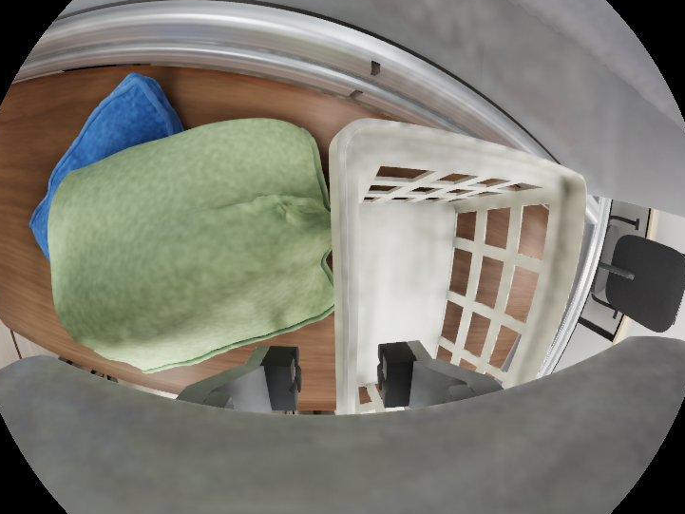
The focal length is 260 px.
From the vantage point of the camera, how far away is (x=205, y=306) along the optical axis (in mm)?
66

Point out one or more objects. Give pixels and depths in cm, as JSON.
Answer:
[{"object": "white basket", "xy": [371, 284], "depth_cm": 12.4}, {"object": "green cloth", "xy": [161, 217], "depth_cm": 5.9}]

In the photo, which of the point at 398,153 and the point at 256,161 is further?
the point at 256,161

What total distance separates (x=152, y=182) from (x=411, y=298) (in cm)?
12.8

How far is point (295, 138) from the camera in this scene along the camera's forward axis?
0.09 m

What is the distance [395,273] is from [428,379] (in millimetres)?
67

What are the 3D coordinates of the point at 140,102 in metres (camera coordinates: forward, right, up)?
(0.064, -0.078, 0.060)

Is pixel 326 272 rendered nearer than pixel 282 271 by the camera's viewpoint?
No

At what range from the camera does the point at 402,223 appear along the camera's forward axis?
120mm

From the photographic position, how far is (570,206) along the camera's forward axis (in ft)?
0.25

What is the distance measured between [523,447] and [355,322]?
50mm

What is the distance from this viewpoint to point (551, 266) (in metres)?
0.09

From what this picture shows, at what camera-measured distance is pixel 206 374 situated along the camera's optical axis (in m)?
0.12

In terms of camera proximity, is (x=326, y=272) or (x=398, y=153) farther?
(x=326, y=272)

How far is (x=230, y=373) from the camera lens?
62 millimetres

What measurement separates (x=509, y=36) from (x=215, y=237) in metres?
0.09

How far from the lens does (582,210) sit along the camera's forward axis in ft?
0.23

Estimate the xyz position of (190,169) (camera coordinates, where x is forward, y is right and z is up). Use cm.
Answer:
(6.5, -4.6, 2.7)
